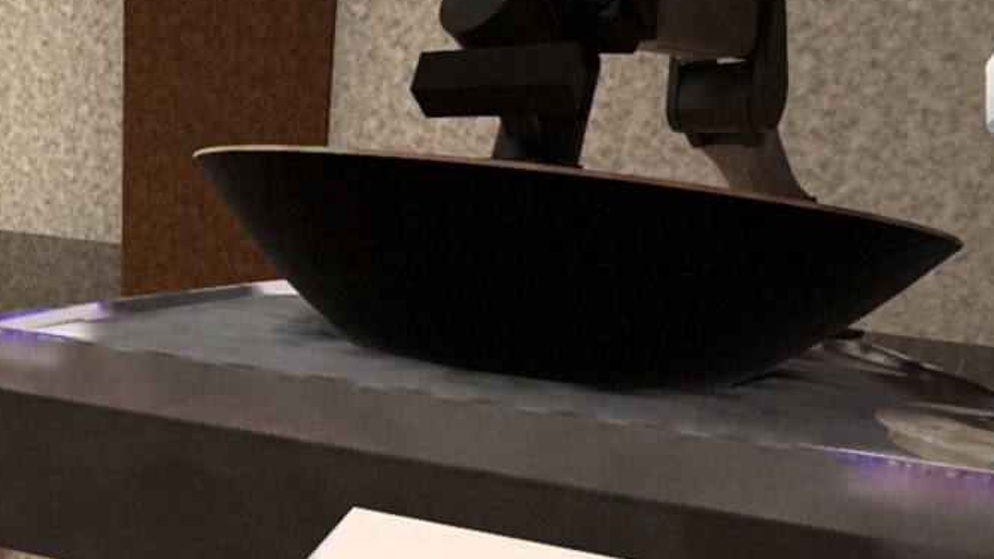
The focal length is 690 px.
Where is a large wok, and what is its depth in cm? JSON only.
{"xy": [634, 322], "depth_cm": 34.6}
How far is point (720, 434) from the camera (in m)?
0.268
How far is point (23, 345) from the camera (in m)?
0.339
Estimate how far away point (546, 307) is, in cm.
34.4
